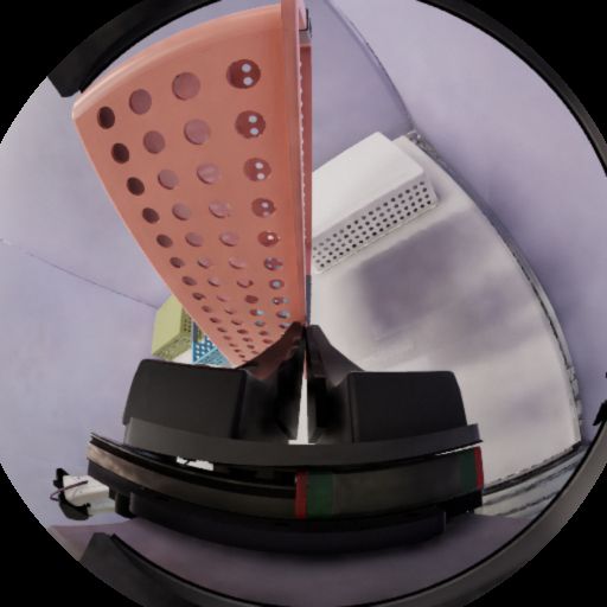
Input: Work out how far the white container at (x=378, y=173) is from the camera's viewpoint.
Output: Close to 355 mm.
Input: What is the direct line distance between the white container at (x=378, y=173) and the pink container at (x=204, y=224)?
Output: I get 377 mm.
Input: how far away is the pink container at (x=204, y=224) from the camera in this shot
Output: Roughly 82 mm from the viewpoint.
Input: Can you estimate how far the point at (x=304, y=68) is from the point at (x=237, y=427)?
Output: Roughly 265 mm in a straight line.
